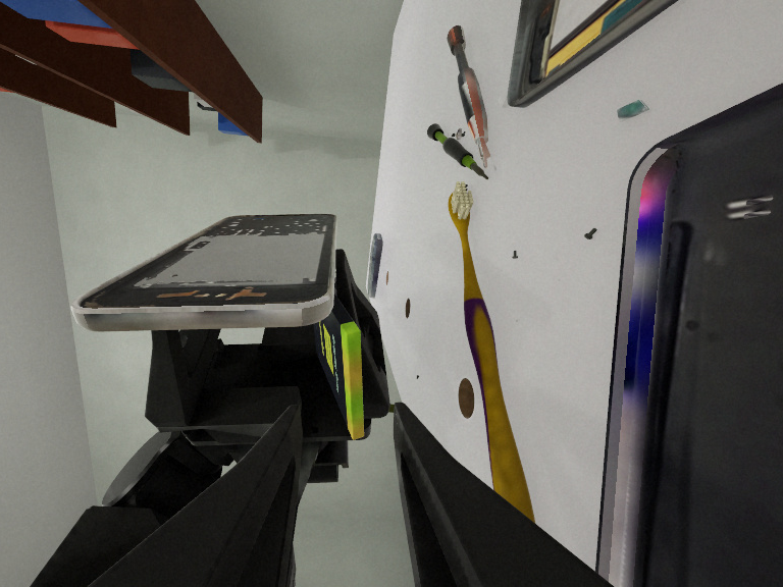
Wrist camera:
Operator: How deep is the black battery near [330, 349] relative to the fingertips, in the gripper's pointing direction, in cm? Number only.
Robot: 3.2
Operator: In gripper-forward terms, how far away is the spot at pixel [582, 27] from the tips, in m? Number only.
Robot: 0.057
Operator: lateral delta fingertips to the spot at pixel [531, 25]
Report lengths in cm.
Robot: 8.4 right
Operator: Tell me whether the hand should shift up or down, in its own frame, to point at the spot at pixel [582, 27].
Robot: up
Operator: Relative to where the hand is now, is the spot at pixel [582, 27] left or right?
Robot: right
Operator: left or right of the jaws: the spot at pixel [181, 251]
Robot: left
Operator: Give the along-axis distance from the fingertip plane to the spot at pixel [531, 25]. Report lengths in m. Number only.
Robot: 0.098
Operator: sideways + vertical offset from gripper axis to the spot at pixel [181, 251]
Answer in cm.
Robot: 7.0 left / 4.3 up
